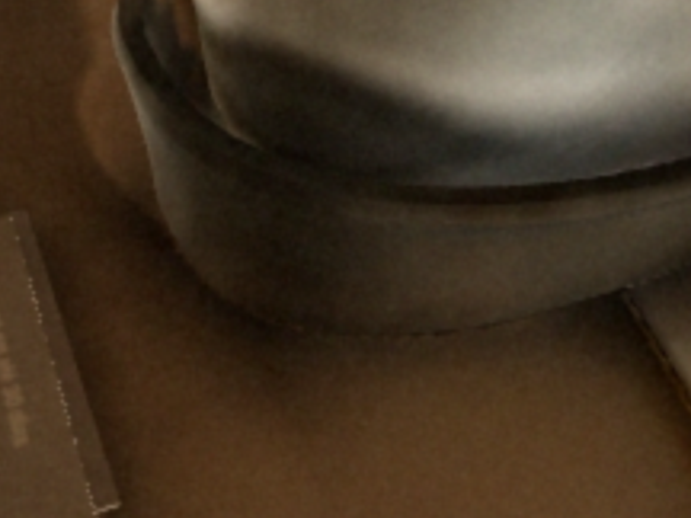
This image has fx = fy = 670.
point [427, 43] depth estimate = 7.2 cm.
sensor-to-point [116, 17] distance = 9.2 cm.
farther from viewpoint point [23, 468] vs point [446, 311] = Point [446, 311].
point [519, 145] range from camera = 8.4 cm.
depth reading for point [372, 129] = 8.0 cm.
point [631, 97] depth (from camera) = 8.3 cm.
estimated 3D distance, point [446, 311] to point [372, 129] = 3.0 cm.
